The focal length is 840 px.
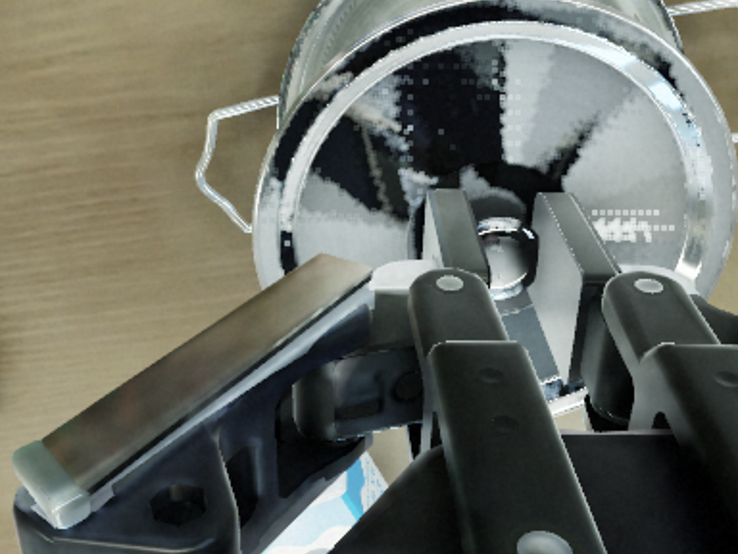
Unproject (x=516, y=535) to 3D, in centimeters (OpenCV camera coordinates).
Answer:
(1.3, 2.3, 7.7)

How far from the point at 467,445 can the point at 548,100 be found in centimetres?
9.4

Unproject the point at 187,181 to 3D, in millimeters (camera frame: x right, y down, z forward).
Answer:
(-54, -28, 246)

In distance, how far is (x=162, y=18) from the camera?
0.224 m

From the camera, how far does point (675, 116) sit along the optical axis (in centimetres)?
16.6

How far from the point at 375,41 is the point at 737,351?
0.084 meters

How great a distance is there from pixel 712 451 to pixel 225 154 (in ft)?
0.589

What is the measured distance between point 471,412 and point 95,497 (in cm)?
4.1

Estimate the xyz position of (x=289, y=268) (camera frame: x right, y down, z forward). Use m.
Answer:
(-0.017, -0.002, 0.178)

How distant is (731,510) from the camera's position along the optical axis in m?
0.083

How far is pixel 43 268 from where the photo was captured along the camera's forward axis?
0.258 meters

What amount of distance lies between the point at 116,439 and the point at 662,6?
0.163 m

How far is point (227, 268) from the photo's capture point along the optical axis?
0.850 feet

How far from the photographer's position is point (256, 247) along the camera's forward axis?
174mm

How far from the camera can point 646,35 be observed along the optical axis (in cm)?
15.6

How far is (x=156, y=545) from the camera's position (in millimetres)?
80

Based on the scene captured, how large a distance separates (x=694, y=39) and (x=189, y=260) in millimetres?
156

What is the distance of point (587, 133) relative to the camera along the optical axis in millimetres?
166
